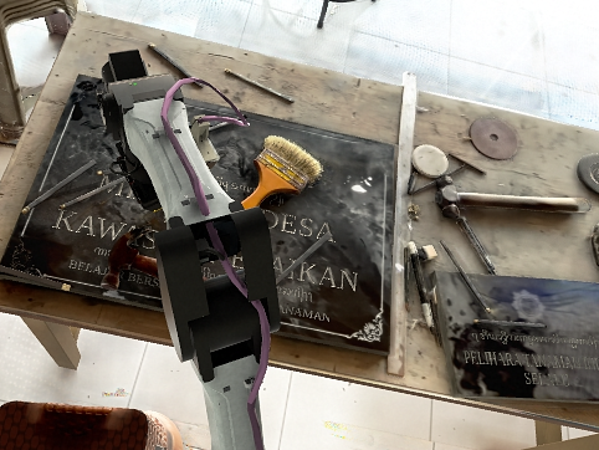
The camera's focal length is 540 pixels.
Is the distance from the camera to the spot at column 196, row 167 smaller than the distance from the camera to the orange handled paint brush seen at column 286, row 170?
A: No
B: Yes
B: Yes
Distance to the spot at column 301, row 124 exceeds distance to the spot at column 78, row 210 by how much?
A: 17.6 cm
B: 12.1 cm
A: 17.6 cm
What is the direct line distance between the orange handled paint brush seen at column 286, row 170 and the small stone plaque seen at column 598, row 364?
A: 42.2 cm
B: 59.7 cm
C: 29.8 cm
B: 59.7 cm
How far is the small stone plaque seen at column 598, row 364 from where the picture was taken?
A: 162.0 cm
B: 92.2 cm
B: 92.2 cm
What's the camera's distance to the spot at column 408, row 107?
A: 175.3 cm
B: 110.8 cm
B: 110.8 cm
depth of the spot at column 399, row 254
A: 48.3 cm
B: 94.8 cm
B: 94.8 cm
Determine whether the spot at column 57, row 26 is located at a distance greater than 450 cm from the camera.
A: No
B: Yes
A: No
